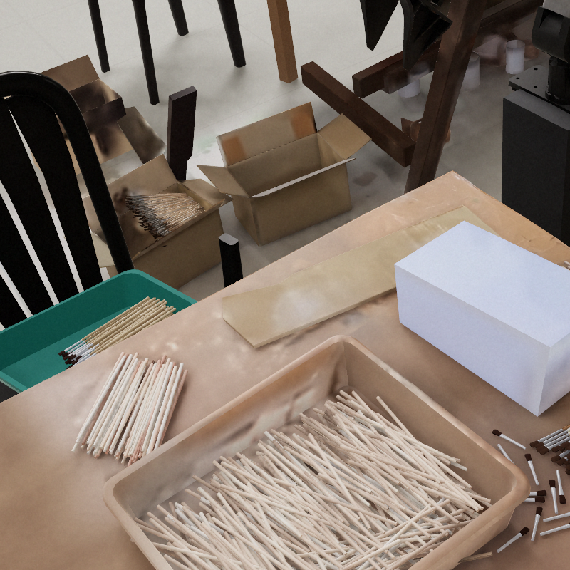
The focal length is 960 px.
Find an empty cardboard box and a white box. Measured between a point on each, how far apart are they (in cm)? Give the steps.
Empty cardboard box: pixel (306, 169), depth ~ 268.7 cm
White box: pixel (527, 301), depth ~ 103.7 cm
Gap in the image plane ~ 52.6 cm
Depth gap = 268.7 - 103.7 = 165.0 cm
Distance = sqrt(gap in the image plane**2 + depth gap**2) = sqrt(52.6**2 + 165.0**2) = 173.2 cm
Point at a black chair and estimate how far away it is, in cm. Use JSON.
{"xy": [18, 172], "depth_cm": 164.3}
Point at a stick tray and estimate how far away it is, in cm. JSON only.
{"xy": [385, 493], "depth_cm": 97.7}
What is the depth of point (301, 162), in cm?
266.1
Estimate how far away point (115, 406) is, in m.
1.117
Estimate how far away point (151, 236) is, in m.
2.561
